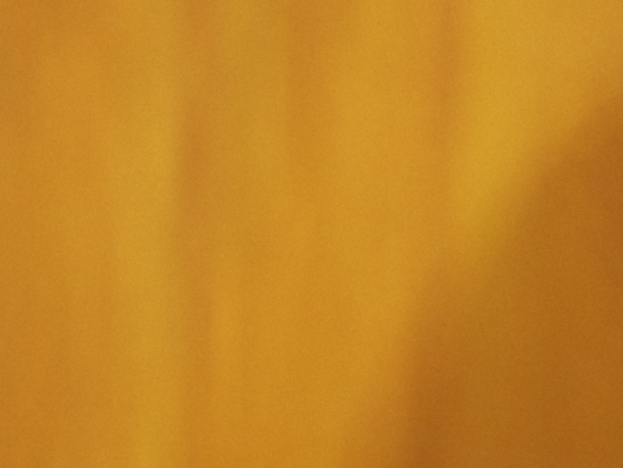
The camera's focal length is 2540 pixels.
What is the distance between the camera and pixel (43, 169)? 46.4cm.
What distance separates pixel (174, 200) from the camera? It's roughly 46.7cm from the lens.
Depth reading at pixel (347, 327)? The camera is 47.7cm from pixel (347, 327).
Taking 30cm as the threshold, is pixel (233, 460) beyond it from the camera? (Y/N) Y
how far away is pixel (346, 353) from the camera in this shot Estimated at 47.9cm.
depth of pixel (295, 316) That's 47.6cm.
